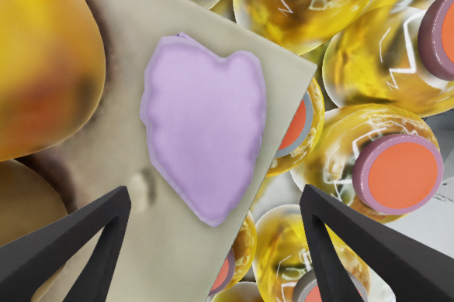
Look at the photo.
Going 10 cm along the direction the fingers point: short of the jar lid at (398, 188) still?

No.

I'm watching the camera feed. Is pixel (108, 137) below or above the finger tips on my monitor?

Above.

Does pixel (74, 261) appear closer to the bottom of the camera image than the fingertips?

Yes.

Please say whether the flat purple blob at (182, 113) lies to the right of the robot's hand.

No.

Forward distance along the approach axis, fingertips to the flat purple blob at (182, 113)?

About 5.5 cm.

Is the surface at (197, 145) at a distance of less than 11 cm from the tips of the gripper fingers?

Yes.

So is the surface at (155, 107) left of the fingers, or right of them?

Left.

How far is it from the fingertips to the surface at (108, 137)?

About 10.1 cm.

